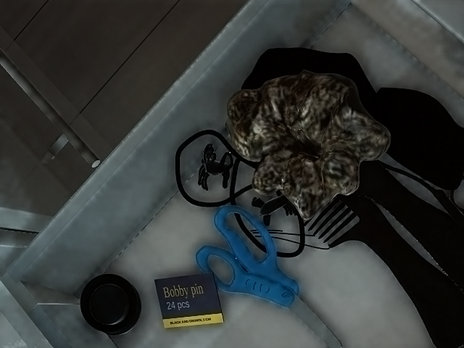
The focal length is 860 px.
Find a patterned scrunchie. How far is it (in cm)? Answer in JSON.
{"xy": [320, 152], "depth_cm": 63.0}
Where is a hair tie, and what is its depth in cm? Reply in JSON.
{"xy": [237, 156], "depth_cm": 65.9}
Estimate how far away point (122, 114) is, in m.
1.429
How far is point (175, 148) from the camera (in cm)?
65.7
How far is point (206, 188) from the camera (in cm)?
67.3
